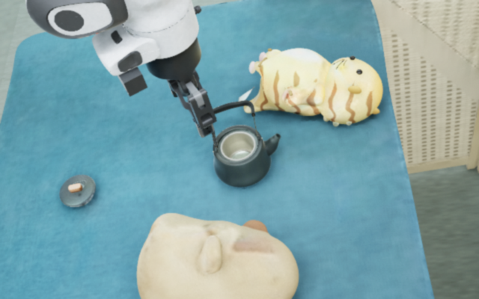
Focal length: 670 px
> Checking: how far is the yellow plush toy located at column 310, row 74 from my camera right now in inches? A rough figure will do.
42 inches
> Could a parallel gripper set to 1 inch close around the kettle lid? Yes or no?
no
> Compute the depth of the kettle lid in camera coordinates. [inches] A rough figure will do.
44 inches
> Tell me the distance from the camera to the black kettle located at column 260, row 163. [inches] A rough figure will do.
42 inches
